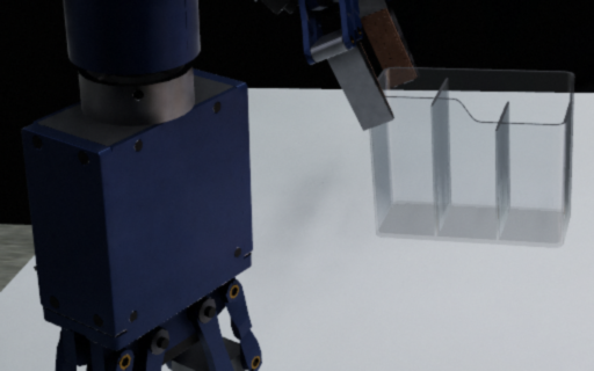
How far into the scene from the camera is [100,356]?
509 millimetres

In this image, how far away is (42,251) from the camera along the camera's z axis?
0.505 metres

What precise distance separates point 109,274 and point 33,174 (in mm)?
46

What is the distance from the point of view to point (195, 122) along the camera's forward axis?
1.648 feet

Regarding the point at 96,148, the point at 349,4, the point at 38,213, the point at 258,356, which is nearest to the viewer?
the point at 96,148

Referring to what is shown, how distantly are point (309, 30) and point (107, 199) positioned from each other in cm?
39.2

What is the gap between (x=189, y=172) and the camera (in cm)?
50.7

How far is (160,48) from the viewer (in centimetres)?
47.3

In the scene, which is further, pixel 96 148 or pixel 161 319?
pixel 161 319

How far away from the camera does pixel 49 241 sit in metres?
0.500

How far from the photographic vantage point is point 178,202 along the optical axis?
0.506m

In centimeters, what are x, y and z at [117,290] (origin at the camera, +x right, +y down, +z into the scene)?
(-6.5, 3.8, 49.1)

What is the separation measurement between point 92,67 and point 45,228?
65 millimetres

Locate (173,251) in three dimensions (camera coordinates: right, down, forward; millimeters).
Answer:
(-47, 25, 511)

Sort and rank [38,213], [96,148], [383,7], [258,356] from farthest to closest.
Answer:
[383,7] → [258,356] → [38,213] → [96,148]

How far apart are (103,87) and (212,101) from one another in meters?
0.046

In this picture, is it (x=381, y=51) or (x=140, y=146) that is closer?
(x=140, y=146)

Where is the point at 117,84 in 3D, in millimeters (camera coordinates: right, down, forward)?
(-64, -36, 481)

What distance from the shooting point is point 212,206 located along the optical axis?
0.524 meters

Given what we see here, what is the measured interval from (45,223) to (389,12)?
18.57 inches

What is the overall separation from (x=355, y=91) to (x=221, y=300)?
0.324 metres

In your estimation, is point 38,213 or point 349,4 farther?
point 349,4

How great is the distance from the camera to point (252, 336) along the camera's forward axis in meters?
0.580
